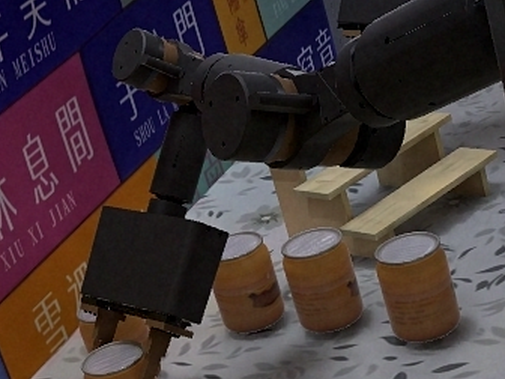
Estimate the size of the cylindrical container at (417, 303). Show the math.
Actual span ≈ 10.5 cm
Opposite edges: (404, 234), (430, 341)
Span in pixels = √((430 − 404)² + (341 − 234)²) = 110 px
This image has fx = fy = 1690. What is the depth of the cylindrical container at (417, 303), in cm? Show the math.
Depth = focal length × actual span ÷ span in pixels = 1690 × 10.5 ÷ 110 = 161.3 cm
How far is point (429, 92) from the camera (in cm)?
109.9
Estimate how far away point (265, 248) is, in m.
1.70
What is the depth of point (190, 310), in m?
1.51
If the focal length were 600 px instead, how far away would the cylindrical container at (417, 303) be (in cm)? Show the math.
Depth = focal length × actual span ÷ span in pixels = 600 × 10.5 ÷ 110 = 57.3 cm
